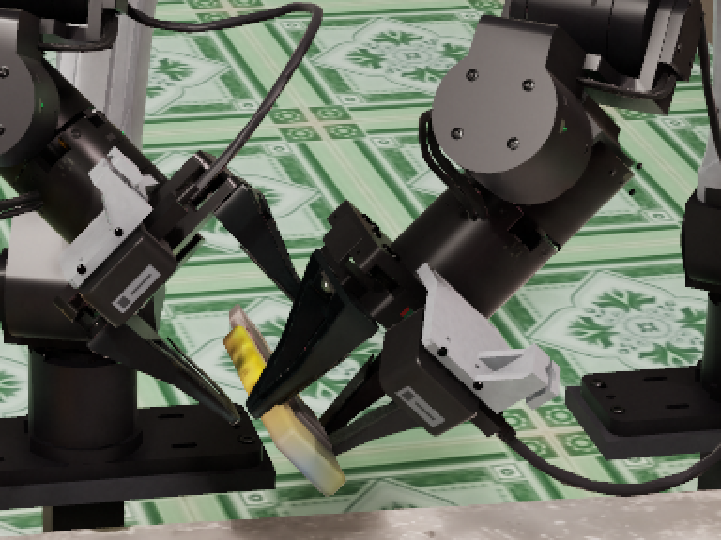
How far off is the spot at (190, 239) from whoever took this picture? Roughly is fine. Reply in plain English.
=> The picture puts the spot at (190, 239) at a depth of 1.3 m.
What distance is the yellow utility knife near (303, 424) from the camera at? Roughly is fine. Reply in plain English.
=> The depth of the yellow utility knife near (303, 424) is 1.3 m.
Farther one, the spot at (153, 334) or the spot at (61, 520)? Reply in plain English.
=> Measured from the camera, the farther of the spot at (153, 334) and the spot at (61, 520) is the spot at (61, 520).
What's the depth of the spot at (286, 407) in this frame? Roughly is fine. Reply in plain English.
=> The z-distance from the camera to the spot at (286, 407) is 1.3 m.
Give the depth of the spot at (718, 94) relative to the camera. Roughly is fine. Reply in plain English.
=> The distance from the camera to the spot at (718, 94) is 1.6 m.
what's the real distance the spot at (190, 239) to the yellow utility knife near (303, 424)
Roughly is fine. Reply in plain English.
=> Between the spot at (190, 239) and the yellow utility knife near (303, 424), the distance is 0.1 m.
